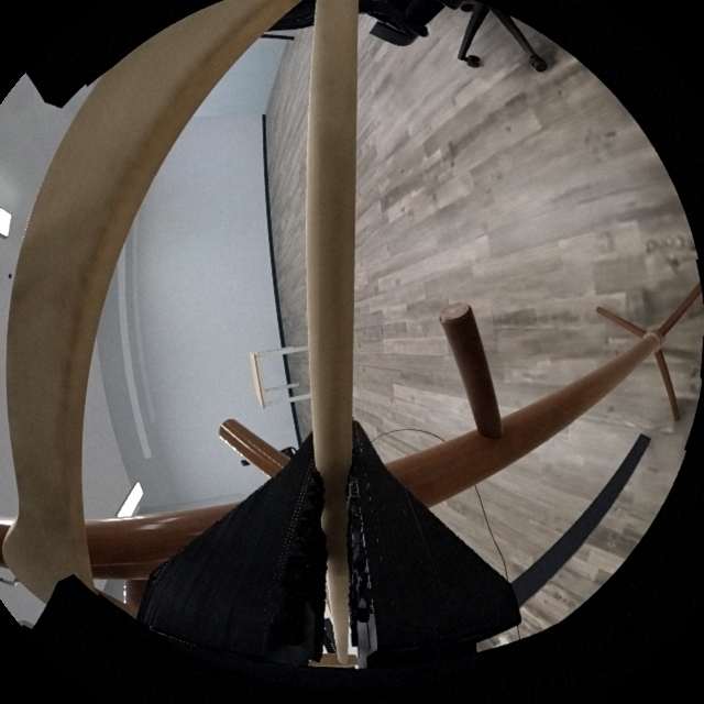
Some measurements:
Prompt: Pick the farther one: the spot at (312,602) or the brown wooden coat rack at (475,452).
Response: brown wooden coat rack at (475,452)

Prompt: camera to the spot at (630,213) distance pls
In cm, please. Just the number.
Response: 50.1

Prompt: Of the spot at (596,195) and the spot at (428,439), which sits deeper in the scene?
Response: spot at (428,439)

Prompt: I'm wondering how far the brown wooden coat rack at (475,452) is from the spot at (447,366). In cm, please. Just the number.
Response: 134.2

